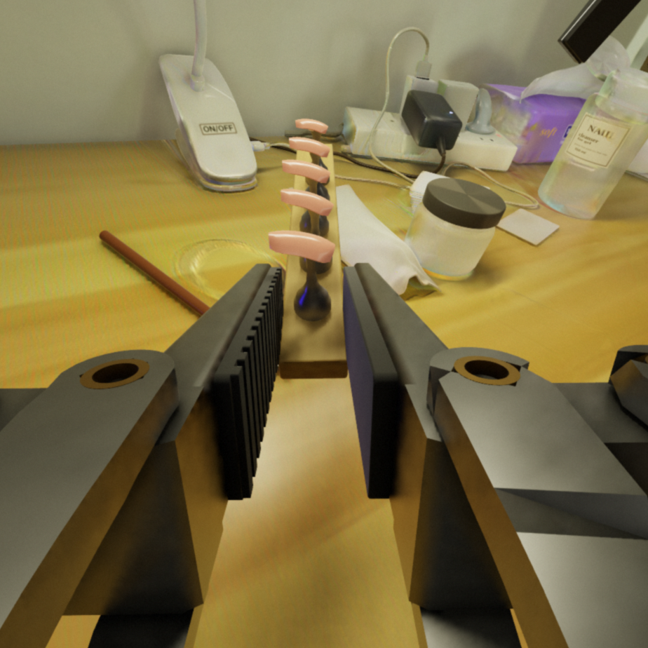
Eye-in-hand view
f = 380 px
i need the depth for the flat white rectangle seen at [517, 224]
[mm] Return JSON. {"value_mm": 334}
Judging from the image, how far is the flat white rectangle seen at [517, 224] from the nail tip stand seen at [315, 305] (mm)? Return JSON. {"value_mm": 299}
How far into the scene is the dark jar lid seen at [489, 209], counting from the camera (mm)? Return JSON. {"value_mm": 233}
Which sits closer to the camera, the nail tip stand seen at [315, 305] or the thin brush seen at [150, 271], in this frame? Return JSON. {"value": "nail tip stand"}
Estimate the camera's range to pixel [52, 569]. [mm] Return JSON. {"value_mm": 20}
